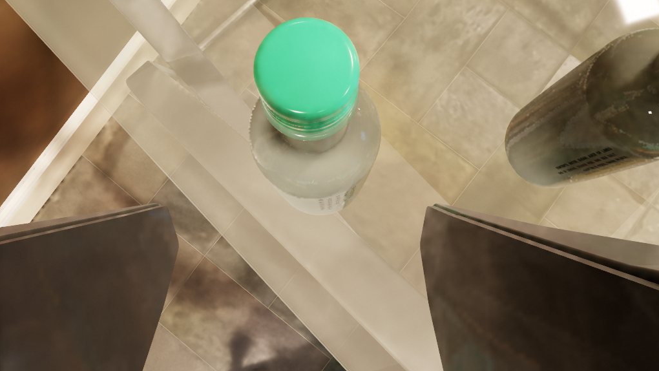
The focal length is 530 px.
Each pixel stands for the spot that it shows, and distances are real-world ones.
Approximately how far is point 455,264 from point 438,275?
0.011 metres

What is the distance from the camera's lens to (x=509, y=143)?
0.912 ft

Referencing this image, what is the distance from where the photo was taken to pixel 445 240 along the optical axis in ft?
0.266

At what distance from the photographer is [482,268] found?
0.064 meters

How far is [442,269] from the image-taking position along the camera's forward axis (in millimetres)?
84

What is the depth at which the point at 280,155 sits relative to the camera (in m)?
0.177

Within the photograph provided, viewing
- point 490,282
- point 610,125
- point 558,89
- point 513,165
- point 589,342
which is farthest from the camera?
point 513,165

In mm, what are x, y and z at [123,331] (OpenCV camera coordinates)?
(-30, 21, 78)

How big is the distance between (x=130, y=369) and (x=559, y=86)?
0.203 m

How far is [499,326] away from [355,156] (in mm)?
123

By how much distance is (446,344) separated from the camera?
0.273ft

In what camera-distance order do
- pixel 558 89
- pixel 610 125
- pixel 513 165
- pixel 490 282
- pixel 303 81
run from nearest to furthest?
1. pixel 490 282
2. pixel 303 81
3. pixel 610 125
4. pixel 558 89
5. pixel 513 165

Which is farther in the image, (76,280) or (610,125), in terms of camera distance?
(610,125)

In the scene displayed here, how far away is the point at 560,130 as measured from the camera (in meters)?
0.219

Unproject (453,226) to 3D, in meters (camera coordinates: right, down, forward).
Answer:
(0.018, 0.006, 0.076)

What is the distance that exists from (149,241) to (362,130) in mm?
104

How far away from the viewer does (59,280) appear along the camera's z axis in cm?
6.0

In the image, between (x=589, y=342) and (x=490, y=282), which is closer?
(x=589, y=342)

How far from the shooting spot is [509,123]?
28.6cm

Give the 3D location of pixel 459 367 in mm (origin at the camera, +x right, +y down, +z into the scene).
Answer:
(19, 26, 76)

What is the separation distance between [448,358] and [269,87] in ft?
0.235
